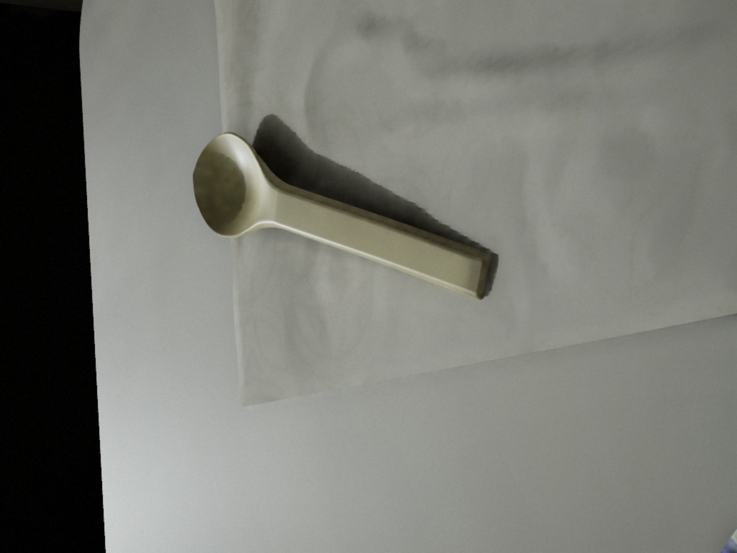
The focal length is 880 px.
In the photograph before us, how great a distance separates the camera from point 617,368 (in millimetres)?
177

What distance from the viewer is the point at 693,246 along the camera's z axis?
160 mm

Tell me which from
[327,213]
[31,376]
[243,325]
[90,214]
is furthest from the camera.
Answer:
[31,376]

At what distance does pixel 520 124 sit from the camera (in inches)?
7.76

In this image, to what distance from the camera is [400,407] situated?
0.774ft

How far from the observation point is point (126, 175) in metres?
0.419

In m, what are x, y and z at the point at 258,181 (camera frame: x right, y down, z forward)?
(-0.036, -0.031, 0.294)

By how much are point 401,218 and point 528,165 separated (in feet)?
0.156

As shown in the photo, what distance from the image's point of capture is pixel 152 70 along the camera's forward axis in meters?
0.394

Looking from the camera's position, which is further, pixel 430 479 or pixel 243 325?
pixel 243 325

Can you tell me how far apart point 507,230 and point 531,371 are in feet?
0.105

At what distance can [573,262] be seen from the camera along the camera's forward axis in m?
0.183

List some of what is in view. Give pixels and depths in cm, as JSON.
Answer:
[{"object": "cream spoon", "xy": [223, 173], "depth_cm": 31.4}]

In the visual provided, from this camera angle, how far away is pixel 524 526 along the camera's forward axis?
0.197 meters

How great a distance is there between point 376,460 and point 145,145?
8.48 inches

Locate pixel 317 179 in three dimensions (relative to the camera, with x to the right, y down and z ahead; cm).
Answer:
(-1.6, -3.0, 27.1)

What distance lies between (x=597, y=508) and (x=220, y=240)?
0.630 feet

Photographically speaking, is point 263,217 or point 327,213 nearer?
point 327,213
